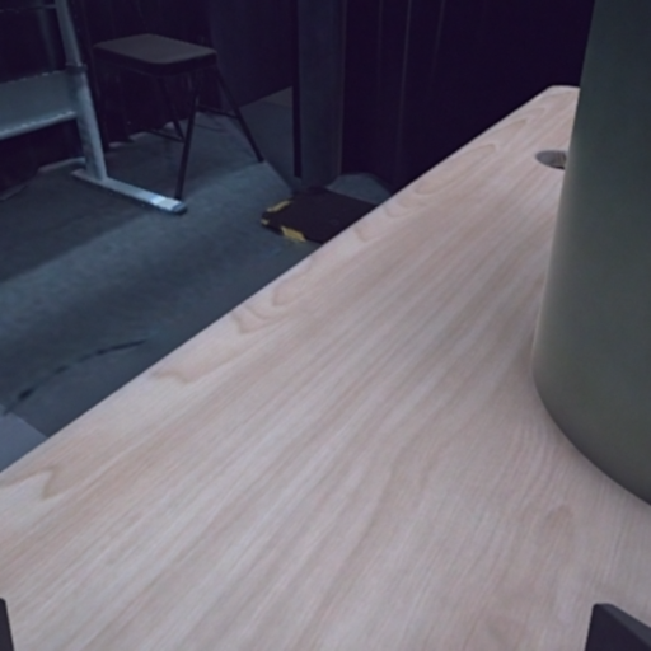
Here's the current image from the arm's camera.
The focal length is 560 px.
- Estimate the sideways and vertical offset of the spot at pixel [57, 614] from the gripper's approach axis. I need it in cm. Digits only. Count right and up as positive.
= (-8.1, -6.2)
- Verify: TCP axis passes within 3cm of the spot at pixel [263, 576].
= no
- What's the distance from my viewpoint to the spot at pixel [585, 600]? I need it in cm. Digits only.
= 18.6
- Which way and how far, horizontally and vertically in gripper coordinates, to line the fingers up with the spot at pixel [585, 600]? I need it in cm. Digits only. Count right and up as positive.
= (9.1, -6.2)
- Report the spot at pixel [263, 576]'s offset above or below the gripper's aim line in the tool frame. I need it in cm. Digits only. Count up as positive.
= -5.8
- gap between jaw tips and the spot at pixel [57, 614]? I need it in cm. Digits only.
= 12.2
